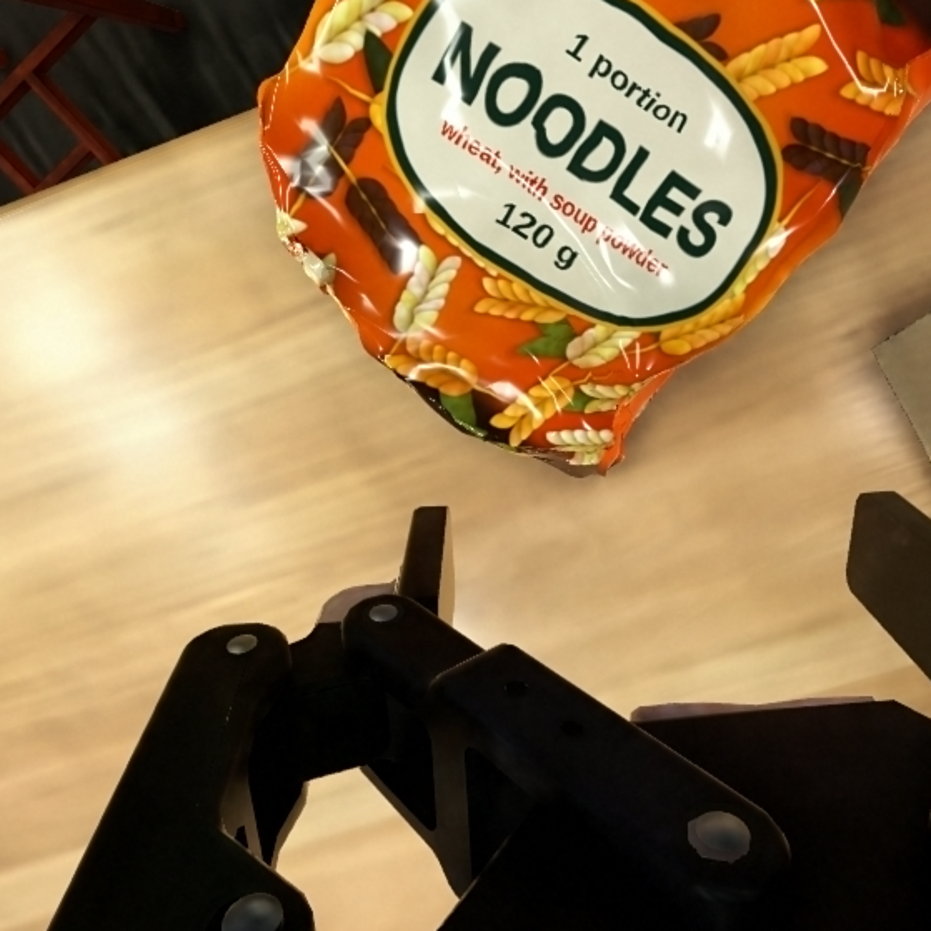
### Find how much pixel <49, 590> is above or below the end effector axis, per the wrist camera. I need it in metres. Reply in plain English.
In the wrist view, the vertical jog that puts the tool tip in line with pixel <49, 590> is 0.061 m down.

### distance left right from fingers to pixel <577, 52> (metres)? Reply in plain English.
The left-right offset of pixel <577, 52> with respect to the end effector is 0.013 m to the left.

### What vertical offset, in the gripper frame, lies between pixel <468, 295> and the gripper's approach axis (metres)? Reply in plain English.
On the wrist cam picture, pixel <468, 295> is away from where the fingers aim, vertically, by 0.040 m up.

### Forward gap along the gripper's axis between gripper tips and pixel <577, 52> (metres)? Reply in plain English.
The fingertips would draw even with pixel <577, 52> after a forward move of 0.035 m.

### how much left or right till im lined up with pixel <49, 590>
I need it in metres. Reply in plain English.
The sideways correction needed to align the end effector with pixel <49, 590> is 0.176 m to the left.

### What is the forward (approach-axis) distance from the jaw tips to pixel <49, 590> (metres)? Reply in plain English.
Measured along the approach axis, the fingertips are short of pixel <49, 590> by 0.078 m.

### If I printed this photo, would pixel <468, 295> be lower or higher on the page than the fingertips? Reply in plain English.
In the photo, pixel <468, 295> appears higher than the fingertips.

